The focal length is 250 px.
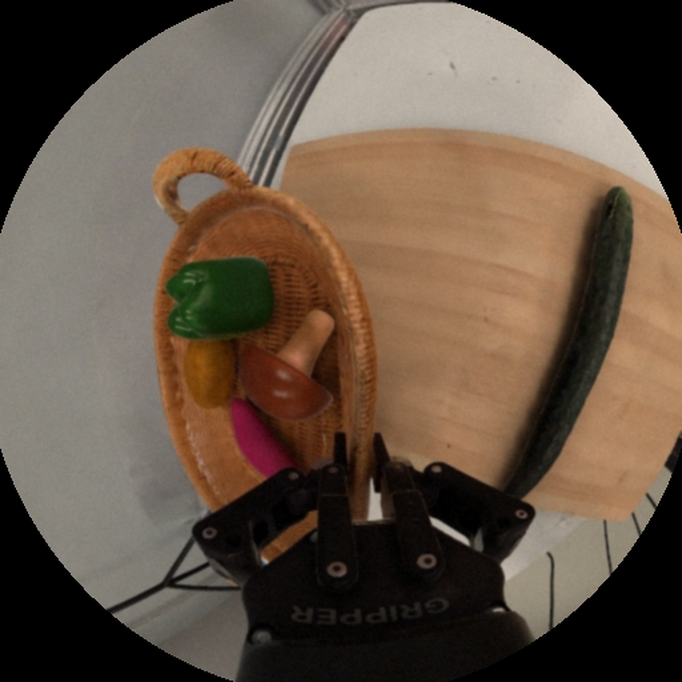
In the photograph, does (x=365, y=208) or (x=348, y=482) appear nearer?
(x=348, y=482)

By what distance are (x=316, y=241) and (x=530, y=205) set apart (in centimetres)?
19.3

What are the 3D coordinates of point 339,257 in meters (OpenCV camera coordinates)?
(-0.001, -0.037, 0.104)

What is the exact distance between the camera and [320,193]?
24.6 centimetres

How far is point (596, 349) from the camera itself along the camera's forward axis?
10.9 centimetres

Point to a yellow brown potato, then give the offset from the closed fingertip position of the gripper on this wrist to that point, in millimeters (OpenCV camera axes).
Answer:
(209,374), offset (-139, -36, 64)

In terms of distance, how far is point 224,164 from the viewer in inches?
4.35

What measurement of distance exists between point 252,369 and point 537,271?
9.07 inches

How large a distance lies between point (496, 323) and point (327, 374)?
0.148m

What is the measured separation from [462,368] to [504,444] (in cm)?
8.7

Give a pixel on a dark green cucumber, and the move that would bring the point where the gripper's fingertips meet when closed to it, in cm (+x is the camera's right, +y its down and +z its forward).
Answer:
[566,402], offset (15.9, -2.2, -2.5)

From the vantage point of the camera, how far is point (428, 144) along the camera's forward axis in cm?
17.9

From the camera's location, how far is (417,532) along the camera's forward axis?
0.061 meters

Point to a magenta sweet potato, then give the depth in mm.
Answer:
[252,433], 210 mm

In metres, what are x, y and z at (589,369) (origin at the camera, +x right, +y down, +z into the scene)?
(0.182, 0.021, 0.113)

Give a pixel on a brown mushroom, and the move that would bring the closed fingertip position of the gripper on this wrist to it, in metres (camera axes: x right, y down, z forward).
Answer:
(291, 392), offset (-0.041, -0.039, -0.011)

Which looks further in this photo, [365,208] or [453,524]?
[365,208]

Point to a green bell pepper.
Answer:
(213,307)

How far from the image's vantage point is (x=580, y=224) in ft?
0.403

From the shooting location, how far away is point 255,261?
0.608 ft

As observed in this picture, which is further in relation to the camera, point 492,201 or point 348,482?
point 492,201

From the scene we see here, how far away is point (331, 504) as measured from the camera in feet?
0.256
